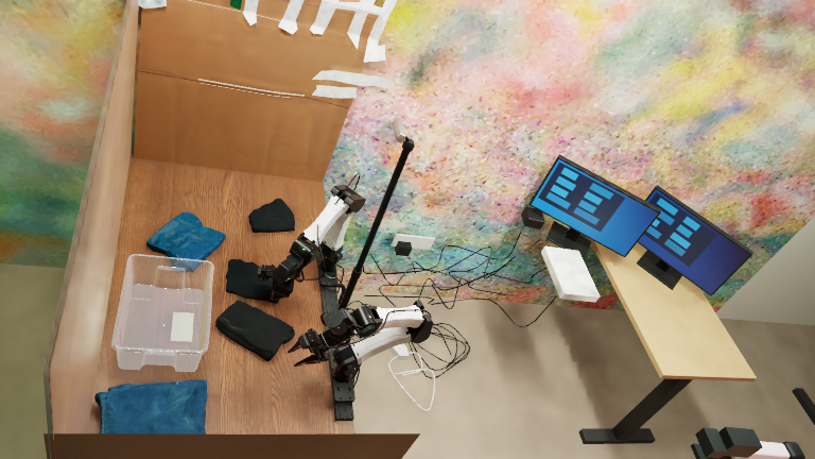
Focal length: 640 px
1. I'm about to grab the folded black cloth at x=270, y=339. How wide is it?
A. 0.5 ft
B. 0.2 ft
A
2. The folded black cloth at x=270, y=339 is how far from the folded blue cloth at x=169, y=241?
A. 1.8 ft
B. 1.3 ft
C. 2.7 ft
D. 3.9 ft
A
3. longest dimension the folded black cloth at x=270, y=339
A. 0.5 ft
B. 0.2 ft
C. 0.3 ft
D. 0.8 ft
D
4. Give me the range from the camera to the folded blue cloth at x=169, y=241.
A. 3.2 ft
B. 2.1 ft
C. 7.8 ft
D. 5.0 ft
C
